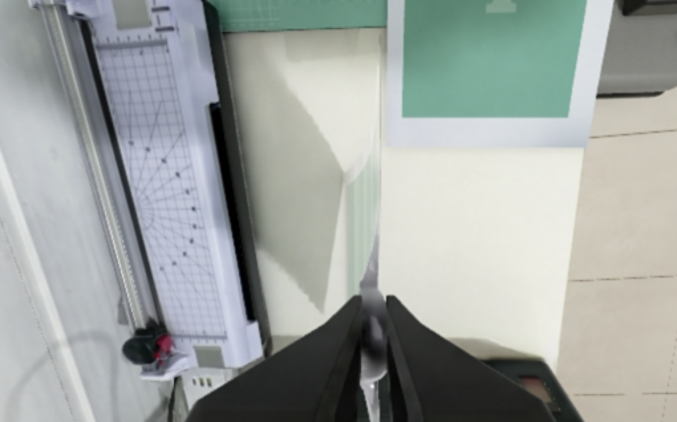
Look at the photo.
Need the closer of the point at column 263, row 357 and the point at column 502, row 349 to the camera.
A) the point at column 263, row 357
B) the point at column 502, row 349
B) the point at column 502, row 349
checking depth order, the point at column 68, row 126 or the point at column 635, row 362 nearer the camera?
A) the point at column 68, row 126
B) the point at column 635, row 362
A) the point at column 68, row 126
Which of these two is further from the camera: the point at column 665, row 388, the point at column 527, row 369?
A) the point at column 527, row 369
B) the point at column 665, row 388
B) the point at column 665, row 388
Camera-to-point at column 174, row 353 range?
A) 61 centimeters
B) 92 centimeters
C) 41 centimeters
C) 41 centimeters
